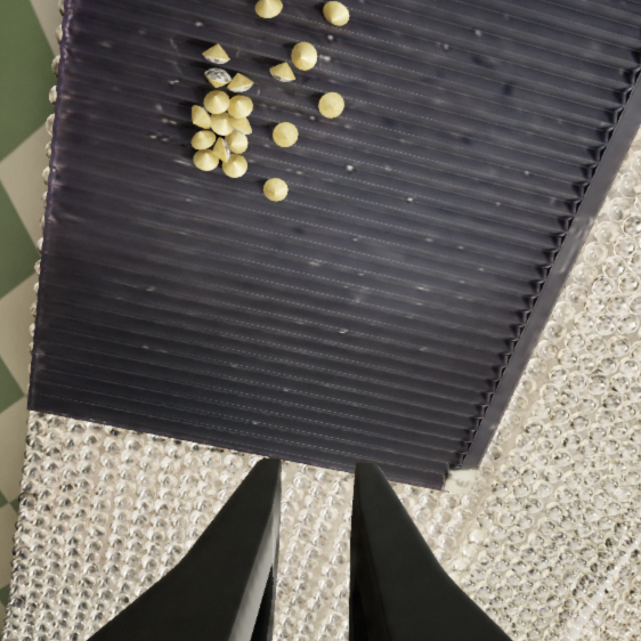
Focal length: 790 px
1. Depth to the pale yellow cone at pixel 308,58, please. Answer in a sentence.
Along the camera's viewing axis, the pale yellow cone at pixel 308,58 is 18.6 centimeters out.
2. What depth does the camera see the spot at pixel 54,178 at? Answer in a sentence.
As far as I can tell, the spot at pixel 54,178 is 20.6 centimeters from the camera.
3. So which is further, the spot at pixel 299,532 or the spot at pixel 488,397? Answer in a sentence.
In this photo, of the spot at pixel 299,532 and the spot at pixel 488,397, the more distant one is the spot at pixel 299,532.
